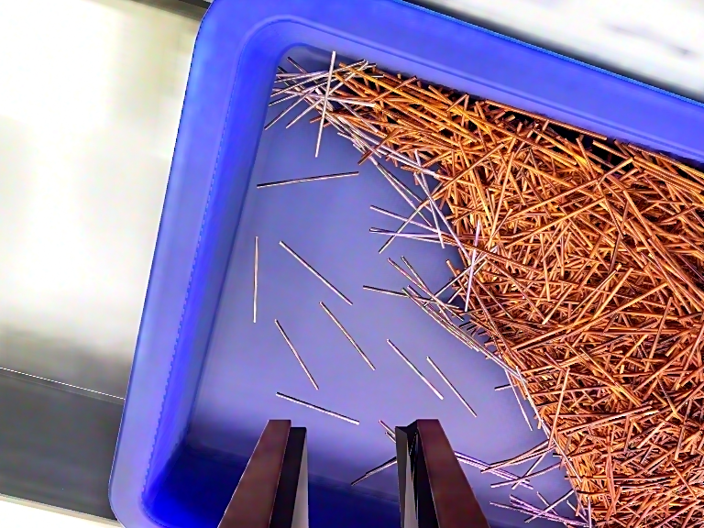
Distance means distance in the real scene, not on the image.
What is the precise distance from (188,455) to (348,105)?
137mm

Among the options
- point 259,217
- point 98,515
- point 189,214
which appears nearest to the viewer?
point 189,214

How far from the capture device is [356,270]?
19.5 centimetres

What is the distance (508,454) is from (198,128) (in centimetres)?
15.6

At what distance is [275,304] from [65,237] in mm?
80

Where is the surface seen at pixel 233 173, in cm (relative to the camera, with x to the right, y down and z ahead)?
(-3.2, -2.4, 16.8)

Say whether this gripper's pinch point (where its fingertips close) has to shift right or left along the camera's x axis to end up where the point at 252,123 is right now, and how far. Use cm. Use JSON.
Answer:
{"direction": "left", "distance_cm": 2.7}

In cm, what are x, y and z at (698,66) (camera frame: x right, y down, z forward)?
(9.5, -5.4, 17.0)

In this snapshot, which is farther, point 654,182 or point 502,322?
point 502,322

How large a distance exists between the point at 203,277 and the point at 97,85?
0.220 ft

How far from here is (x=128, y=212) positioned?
209 mm

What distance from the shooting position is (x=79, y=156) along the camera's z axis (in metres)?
0.199

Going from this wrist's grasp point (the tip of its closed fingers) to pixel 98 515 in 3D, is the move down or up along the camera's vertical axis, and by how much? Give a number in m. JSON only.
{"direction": "down", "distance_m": 0.047}

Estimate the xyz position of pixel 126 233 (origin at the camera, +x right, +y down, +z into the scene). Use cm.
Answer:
(-7.7, -1.1, 21.4)

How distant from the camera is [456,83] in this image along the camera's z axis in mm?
155

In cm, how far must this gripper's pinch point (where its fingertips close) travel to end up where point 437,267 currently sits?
9.1

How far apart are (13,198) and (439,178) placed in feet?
0.469

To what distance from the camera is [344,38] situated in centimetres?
14.2

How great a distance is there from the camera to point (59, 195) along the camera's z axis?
0.680 ft

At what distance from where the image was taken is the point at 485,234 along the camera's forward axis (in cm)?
18.1

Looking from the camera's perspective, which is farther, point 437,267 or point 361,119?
point 437,267

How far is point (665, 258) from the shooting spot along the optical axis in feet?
0.538

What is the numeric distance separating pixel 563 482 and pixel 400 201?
0.412 ft

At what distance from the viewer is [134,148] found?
196 mm

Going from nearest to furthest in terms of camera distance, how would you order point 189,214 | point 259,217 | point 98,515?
1. point 189,214
2. point 259,217
3. point 98,515

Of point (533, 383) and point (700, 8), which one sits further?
point (533, 383)

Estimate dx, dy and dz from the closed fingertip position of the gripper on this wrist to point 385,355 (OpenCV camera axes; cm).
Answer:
(1.1, -1.1, 9.1)
